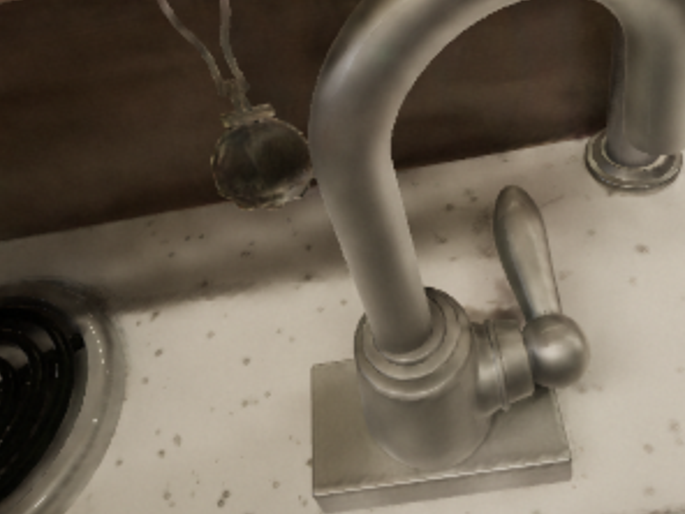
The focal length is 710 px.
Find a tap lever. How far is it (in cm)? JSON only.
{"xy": [547, 357], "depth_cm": 22.9}
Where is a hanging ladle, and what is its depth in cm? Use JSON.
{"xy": [246, 167], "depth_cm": 27.2}
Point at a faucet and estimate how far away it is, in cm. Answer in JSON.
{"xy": [468, 436], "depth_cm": 23.1}
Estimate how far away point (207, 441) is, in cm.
28.2
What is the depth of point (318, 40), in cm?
30.5
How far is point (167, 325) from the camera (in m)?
0.323
